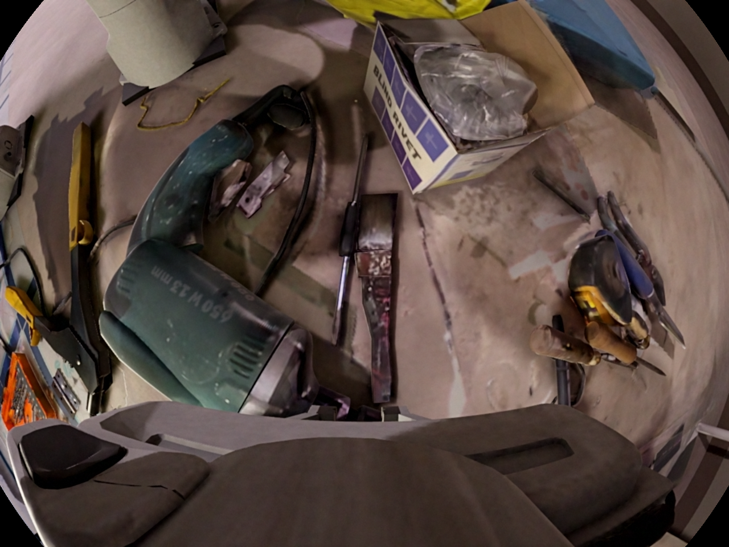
depth to the spot at x=486, y=293 (cm): 29.4
the teal electric drill near x=221, y=351 distance from viewpoint (cm): 18.1
the blind rivet box near x=514, y=28 distance from viewpoint (cm): 20.5
